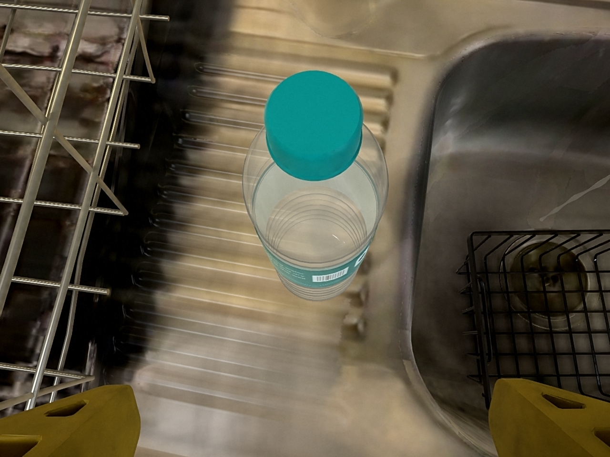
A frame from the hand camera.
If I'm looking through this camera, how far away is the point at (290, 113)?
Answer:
Around 12.3 cm.
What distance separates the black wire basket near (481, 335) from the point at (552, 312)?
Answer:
I'd say 14.6 cm.
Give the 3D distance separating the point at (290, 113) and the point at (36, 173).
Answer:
It comes to 8.5 cm.
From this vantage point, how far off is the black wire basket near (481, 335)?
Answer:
38.8 cm from the camera.
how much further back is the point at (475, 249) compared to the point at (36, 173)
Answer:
It's 32.4 cm farther away.
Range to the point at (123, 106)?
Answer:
The point at (123, 106) sits about 33.7 cm away.
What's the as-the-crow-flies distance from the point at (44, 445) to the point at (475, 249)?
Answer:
roughly 45.5 cm
